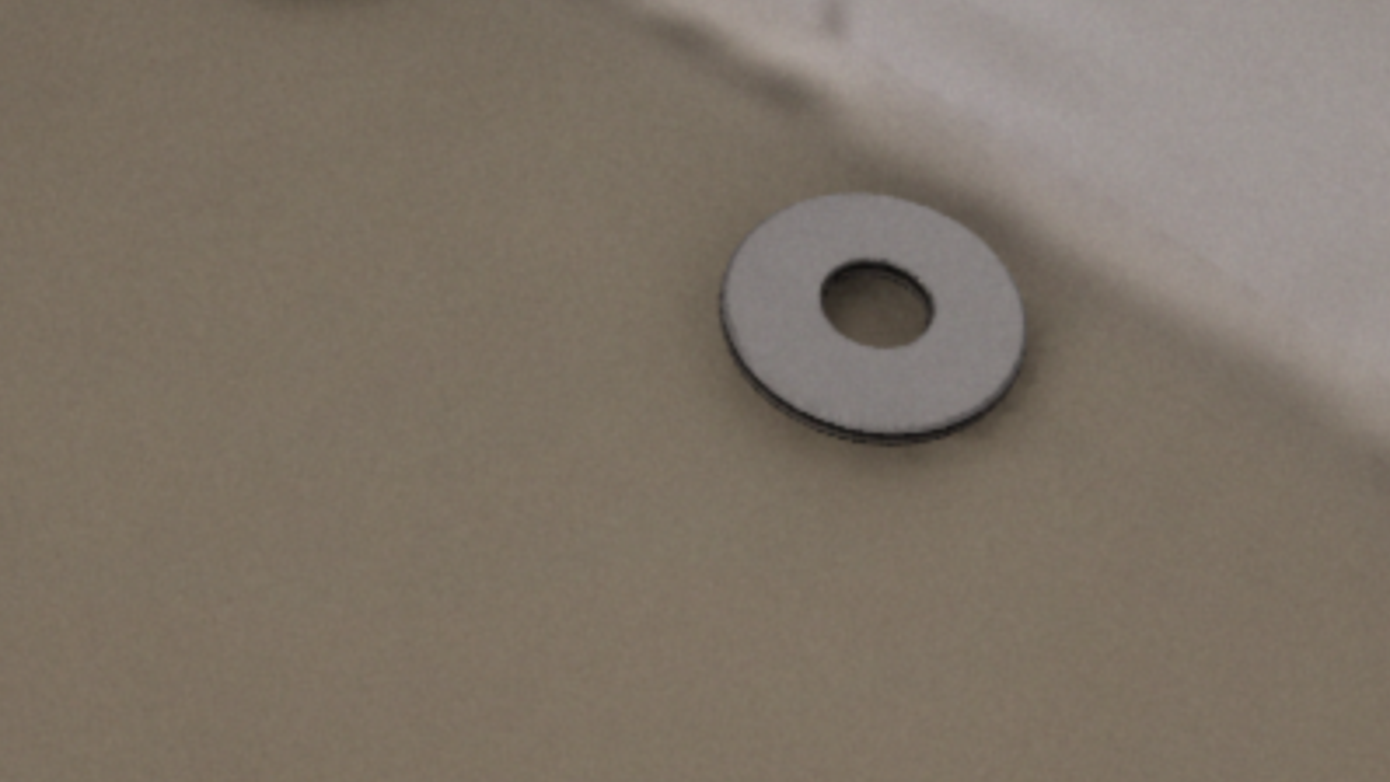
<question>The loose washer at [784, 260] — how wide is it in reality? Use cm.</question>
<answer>Best guess: 2.0 cm.</answer>
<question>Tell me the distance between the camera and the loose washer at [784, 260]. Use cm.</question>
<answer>Maybe 8.9 cm.</answer>
